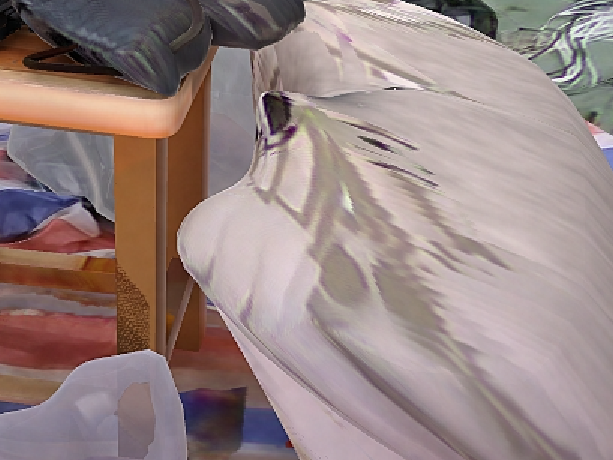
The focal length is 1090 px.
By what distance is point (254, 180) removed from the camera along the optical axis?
78.2 cm

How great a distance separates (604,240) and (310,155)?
0.768ft

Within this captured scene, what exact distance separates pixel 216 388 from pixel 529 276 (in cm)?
44.0

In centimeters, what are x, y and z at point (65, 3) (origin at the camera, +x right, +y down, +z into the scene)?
(-17.4, -16.3, 78.9)

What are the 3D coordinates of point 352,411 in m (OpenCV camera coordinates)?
(0.031, 0.121, 0.733)

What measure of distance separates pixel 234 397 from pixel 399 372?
42.2 cm

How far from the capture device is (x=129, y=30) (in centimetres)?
76.5

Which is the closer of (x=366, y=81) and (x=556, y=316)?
(x=556, y=316)

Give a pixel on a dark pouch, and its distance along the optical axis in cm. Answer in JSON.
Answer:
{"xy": [92, 18], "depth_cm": 77.9}

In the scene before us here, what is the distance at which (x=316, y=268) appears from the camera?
71.6cm

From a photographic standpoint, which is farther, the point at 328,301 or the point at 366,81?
the point at 366,81

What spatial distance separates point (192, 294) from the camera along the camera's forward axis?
1.090 metres

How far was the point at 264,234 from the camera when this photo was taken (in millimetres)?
745

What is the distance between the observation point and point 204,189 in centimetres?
103.2

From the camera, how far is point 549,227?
30.99 inches

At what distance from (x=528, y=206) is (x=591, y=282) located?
75mm

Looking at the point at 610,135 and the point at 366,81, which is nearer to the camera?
the point at 366,81

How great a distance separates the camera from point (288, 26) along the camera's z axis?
86.3cm
